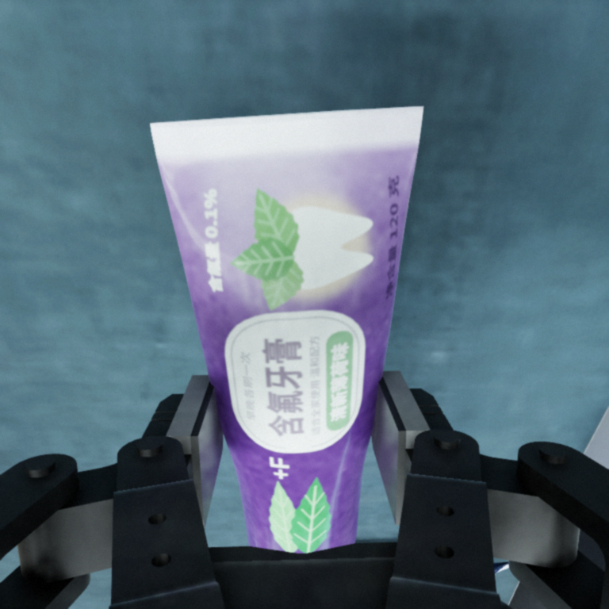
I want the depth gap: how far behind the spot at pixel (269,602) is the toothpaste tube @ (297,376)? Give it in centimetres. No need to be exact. approx. 6cm
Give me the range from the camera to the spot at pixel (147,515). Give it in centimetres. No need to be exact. approx. 8cm
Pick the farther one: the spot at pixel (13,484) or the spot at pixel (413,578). the spot at pixel (13,484)
